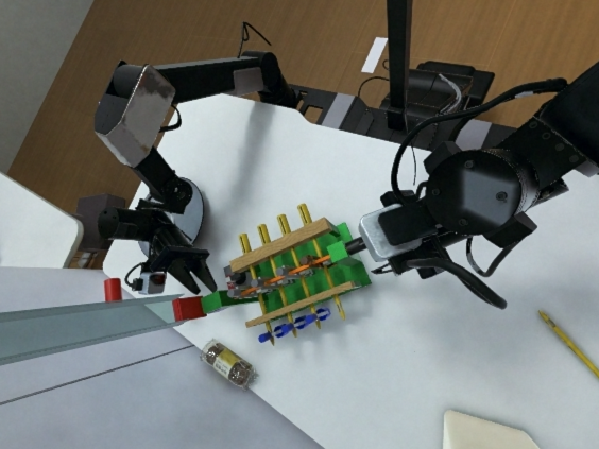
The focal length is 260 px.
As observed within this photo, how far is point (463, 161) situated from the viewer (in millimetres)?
170

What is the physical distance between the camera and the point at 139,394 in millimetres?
425

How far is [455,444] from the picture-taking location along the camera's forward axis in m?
0.324

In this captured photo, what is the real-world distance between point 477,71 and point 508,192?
45.18 inches

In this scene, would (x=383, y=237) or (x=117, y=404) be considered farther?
(x=117, y=404)

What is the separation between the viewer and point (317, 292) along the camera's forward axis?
51.9 cm

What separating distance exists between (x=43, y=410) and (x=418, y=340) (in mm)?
536

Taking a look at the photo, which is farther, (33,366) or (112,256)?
(112,256)

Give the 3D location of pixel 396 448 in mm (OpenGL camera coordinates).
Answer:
(158, -363, -430)

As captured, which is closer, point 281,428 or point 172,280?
point 281,428

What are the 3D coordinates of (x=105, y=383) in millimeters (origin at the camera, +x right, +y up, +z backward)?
(-298, -245, -417)

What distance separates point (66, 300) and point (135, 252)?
0.622ft

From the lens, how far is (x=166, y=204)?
20.45 inches

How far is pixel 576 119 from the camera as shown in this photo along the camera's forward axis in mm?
177

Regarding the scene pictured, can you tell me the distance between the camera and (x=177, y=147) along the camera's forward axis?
2.493 ft

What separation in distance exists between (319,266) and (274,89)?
488mm

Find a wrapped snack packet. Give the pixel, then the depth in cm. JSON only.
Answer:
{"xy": [222, 357], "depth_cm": 54.8}

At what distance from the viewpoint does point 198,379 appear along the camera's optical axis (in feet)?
1.684
